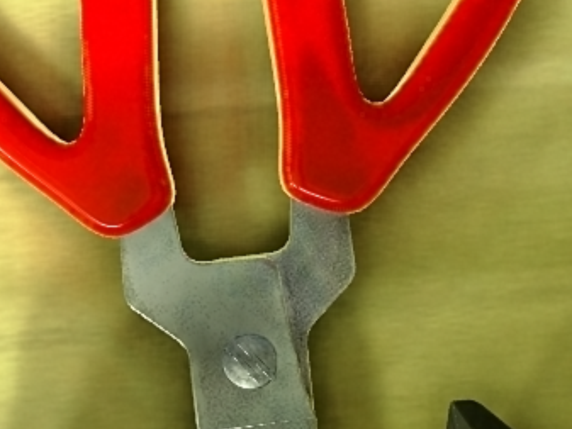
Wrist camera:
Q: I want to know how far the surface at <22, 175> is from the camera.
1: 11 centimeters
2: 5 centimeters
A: 1
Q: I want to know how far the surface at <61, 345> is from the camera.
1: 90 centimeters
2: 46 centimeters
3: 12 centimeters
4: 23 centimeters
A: 3
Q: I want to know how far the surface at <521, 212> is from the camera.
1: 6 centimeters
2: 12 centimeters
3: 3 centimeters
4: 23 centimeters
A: 2
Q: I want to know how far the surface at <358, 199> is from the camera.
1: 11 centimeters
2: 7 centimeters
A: 1
